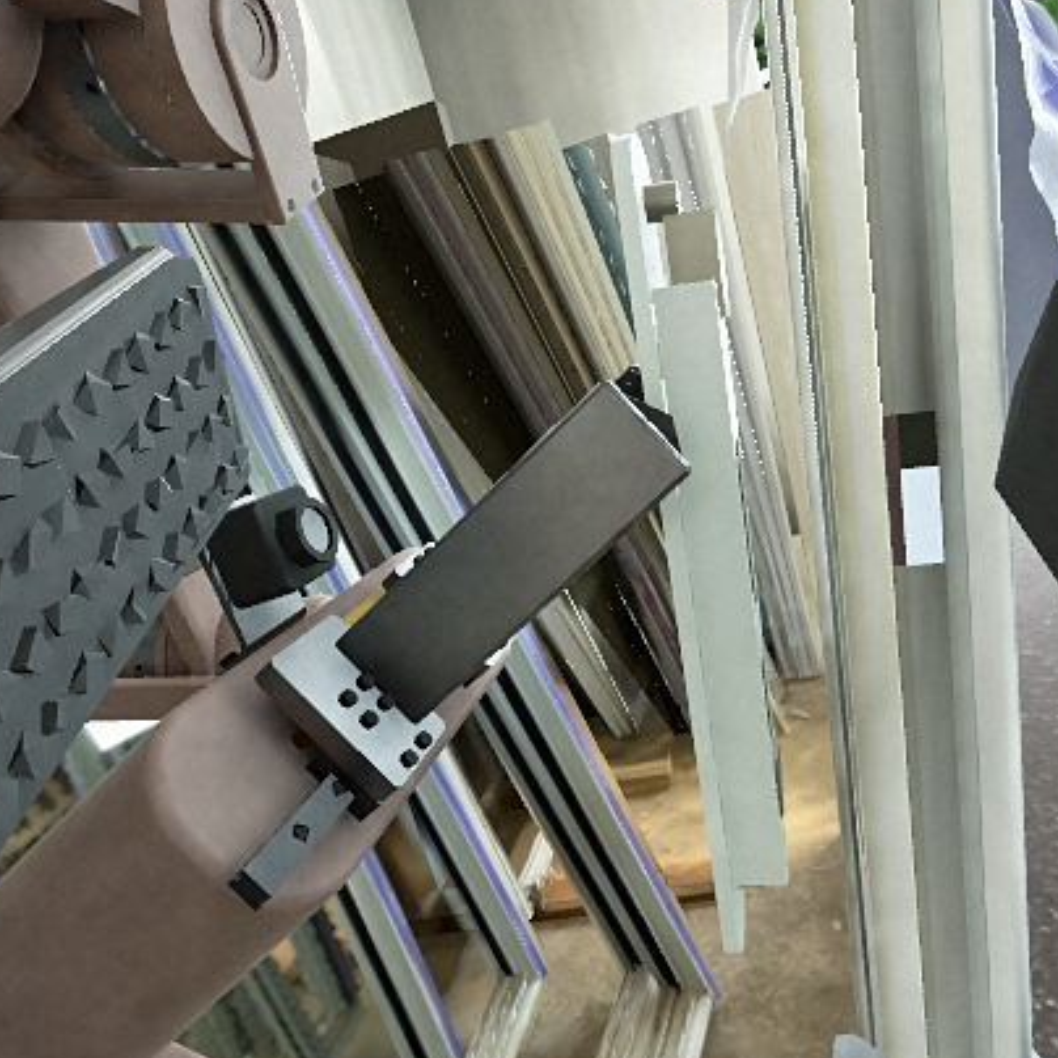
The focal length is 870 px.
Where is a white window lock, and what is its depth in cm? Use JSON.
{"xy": [666, 333], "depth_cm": 18.0}
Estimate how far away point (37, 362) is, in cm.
6.3
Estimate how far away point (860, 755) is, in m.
0.18
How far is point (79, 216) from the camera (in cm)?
34.4
